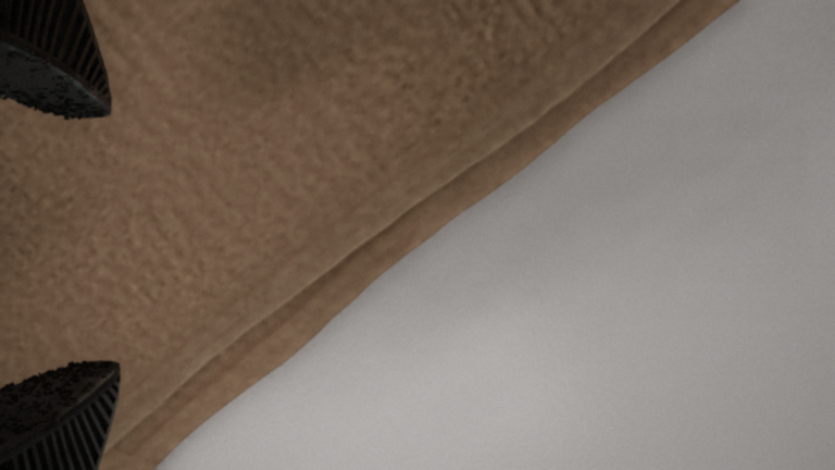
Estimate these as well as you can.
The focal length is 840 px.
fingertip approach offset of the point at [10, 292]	5 cm
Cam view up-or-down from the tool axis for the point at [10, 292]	down
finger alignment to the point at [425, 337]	7 cm to the right, then 3 cm down
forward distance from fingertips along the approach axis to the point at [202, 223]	5 cm
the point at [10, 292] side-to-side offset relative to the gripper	5 cm to the left
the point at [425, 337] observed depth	29 cm
